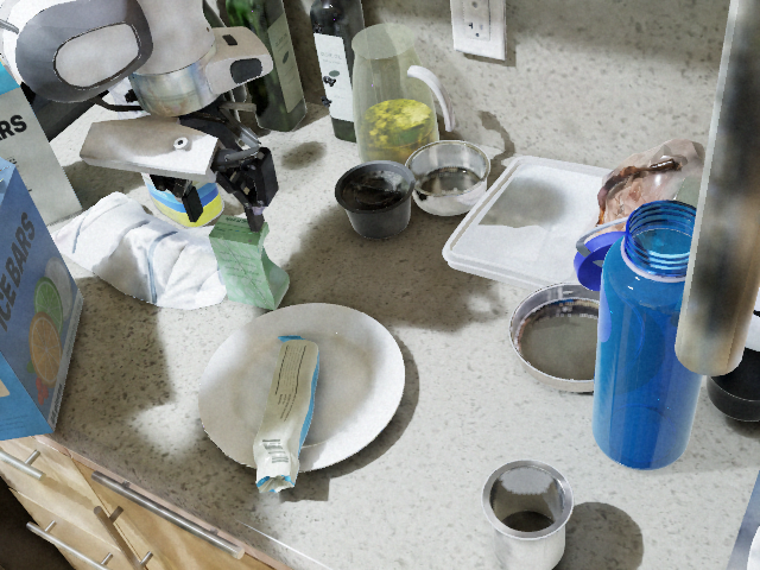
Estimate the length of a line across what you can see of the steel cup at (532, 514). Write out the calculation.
Actual size ≈ 7.2 cm
Edge pixels: (484, 514), (572, 514)
Size in the image = 572 − 484 = 88 px
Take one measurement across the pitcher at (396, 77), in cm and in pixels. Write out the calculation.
Actual size ≈ 16.8 cm
Edge pixels: (388, 22), (409, 156)
Size in the image = √((409 − 388)² + (156 − 22)²) = 136 px
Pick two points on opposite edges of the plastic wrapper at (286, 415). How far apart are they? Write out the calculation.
Actual size ≈ 4.8 cm
Edge pixels: (265, 410), (311, 421)
Size in the image = √((311 − 265)² + (421 − 410)²) = 47 px
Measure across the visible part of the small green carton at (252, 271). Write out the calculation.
Actual size ≈ 11.8 cm
Edge pixels: (234, 216), (265, 308)
Size in the image = √((265 − 234)² + (308 − 216)²) = 97 px
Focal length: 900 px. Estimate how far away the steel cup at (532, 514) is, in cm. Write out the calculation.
Depth = focal length × actual size / size in the image = 900 × 7.2 / 88 = 73.6 cm
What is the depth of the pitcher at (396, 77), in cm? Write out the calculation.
Depth = focal length × actual size / size in the image = 900 × 16.8 / 136 = 111.2 cm
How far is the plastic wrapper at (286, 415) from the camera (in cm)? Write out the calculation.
Depth = focal length × actual size / size in the image = 900 × 4.8 / 47 = 91.9 cm
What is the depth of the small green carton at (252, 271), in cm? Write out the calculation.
Depth = focal length × actual size / size in the image = 900 × 11.8 / 97 = 109.5 cm
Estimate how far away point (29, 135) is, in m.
1.135
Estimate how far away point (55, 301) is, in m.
1.032
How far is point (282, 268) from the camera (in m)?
1.111
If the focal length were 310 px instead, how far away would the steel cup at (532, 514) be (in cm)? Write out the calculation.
Depth = focal length × actual size / size in the image = 310 × 7.2 / 88 = 25.4 cm
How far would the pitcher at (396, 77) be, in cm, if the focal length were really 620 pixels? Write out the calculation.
Depth = focal length × actual size / size in the image = 620 × 16.8 / 136 = 76.6 cm
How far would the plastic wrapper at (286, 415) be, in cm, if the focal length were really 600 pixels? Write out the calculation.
Depth = focal length × actual size / size in the image = 600 × 4.8 / 47 = 61.3 cm
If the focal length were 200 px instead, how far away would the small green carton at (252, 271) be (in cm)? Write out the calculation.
Depth = focal length × actual size / size in the image = 200 × 11.8 / 97 = 24.3 cm
